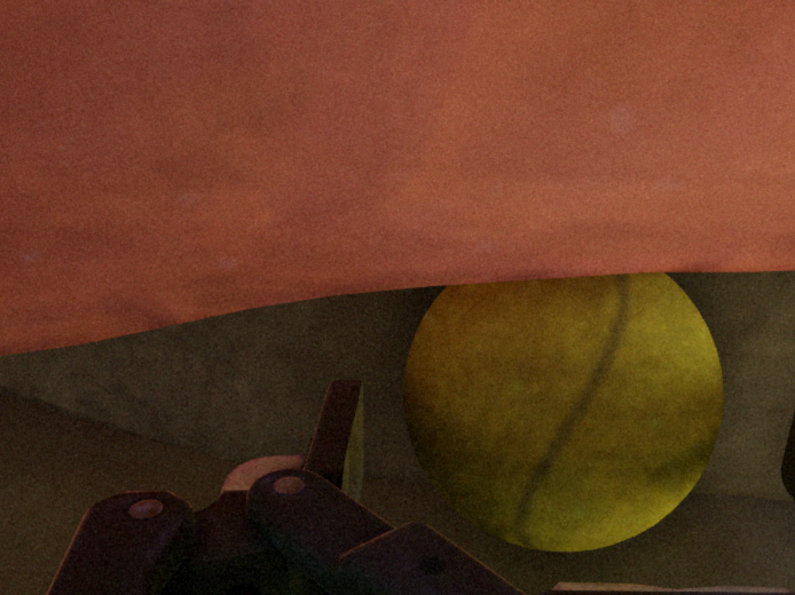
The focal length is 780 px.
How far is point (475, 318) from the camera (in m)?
0.14
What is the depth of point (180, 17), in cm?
6.3
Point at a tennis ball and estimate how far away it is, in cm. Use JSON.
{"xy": [514, 363], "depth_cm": 13.5}
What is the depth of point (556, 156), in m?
0.08
